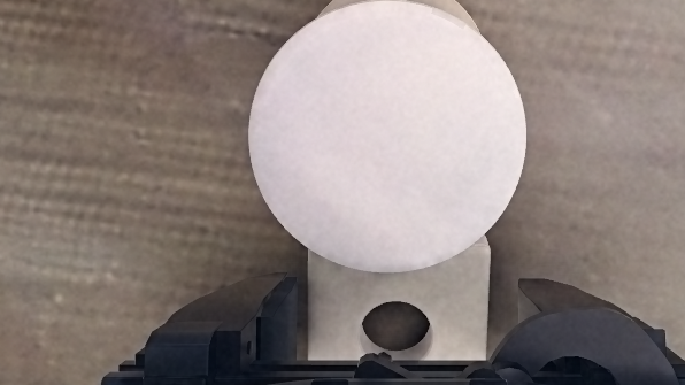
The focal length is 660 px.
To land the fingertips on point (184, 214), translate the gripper 0.055 meters left, 0.026 meters up and 0.006 meters forward.
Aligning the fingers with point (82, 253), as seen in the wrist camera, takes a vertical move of 0.016 meters up.
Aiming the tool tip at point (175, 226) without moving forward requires 0.058 meters left and 0.023 meters up.
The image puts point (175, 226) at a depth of 0.165 meters.
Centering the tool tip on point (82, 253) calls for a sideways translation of 0.081 meters left.
